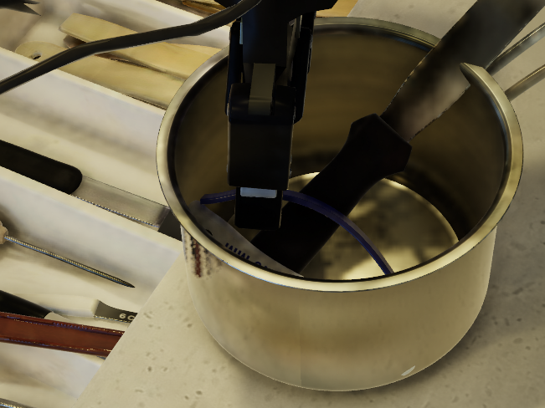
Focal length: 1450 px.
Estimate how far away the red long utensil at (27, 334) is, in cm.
87.0
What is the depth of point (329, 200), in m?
0.72
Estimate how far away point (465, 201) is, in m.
0.77
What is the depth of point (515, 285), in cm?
75.5
